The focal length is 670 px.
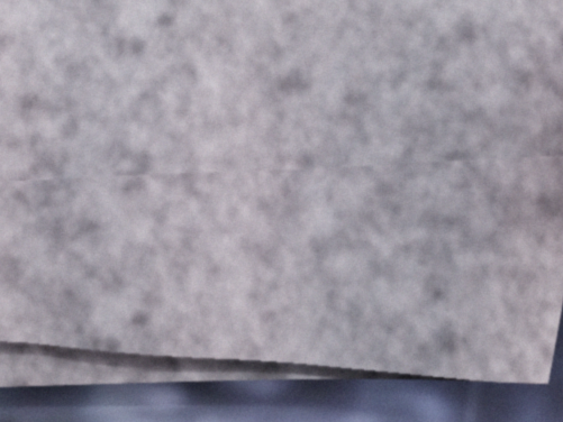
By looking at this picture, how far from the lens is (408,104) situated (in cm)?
6.9

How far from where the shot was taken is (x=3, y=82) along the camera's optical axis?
0.222 ft

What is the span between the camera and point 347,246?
70 mm

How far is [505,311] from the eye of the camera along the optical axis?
0.07 metres

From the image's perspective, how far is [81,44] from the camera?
0.07 m

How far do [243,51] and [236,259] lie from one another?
0.072 feet

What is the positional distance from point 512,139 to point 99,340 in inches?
1.83

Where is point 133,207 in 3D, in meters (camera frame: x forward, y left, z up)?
(0.068, 0.015, 0.000)

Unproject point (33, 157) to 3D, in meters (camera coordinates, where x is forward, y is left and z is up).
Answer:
(0.068, 0.026, 0.006)

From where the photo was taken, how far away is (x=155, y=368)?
2.91 inches

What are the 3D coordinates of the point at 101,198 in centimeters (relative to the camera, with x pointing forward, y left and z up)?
(6.8, 1.8, 0.1)

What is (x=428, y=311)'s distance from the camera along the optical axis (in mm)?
69

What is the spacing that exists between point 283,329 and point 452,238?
0.02 metres

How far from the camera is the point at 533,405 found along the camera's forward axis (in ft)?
0.29

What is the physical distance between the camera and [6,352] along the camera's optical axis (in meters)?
0.07

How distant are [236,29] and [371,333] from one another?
1.35 inches
